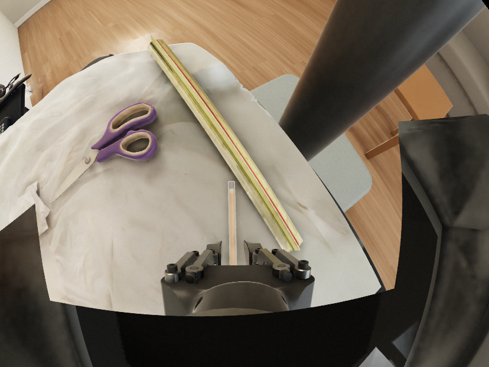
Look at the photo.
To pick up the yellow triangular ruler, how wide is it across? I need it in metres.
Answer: roughly 0.026 meters
